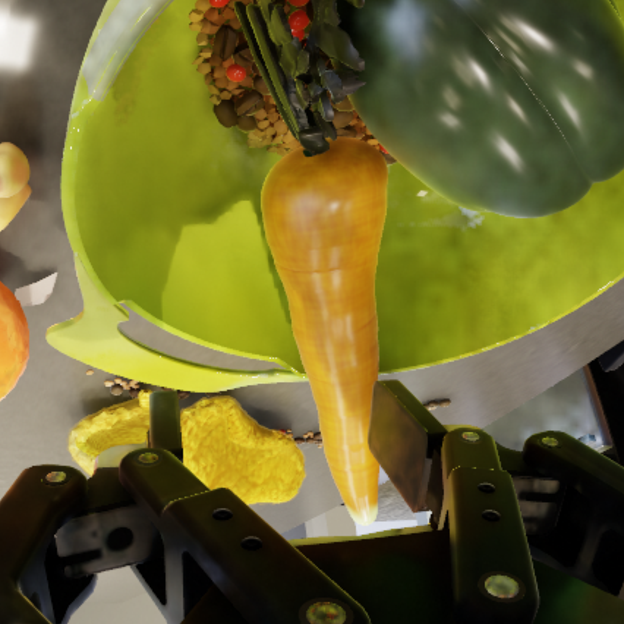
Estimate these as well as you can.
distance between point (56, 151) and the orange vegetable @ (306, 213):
121 mm
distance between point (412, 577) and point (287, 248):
110 mm
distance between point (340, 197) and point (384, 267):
90 mm
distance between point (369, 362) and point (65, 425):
336 mm
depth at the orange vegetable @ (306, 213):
169 mm
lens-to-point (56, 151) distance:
227 mm
